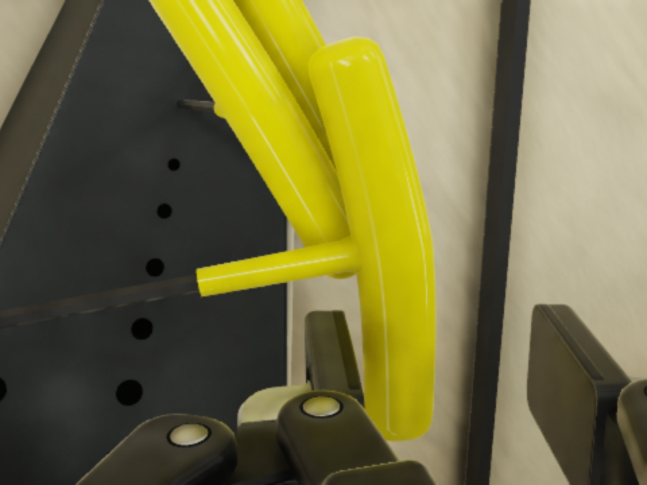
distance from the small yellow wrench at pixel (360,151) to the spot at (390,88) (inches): 0.5
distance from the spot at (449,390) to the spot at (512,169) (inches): 3.6
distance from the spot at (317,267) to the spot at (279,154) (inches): 0.9
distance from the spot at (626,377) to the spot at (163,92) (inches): 6.2
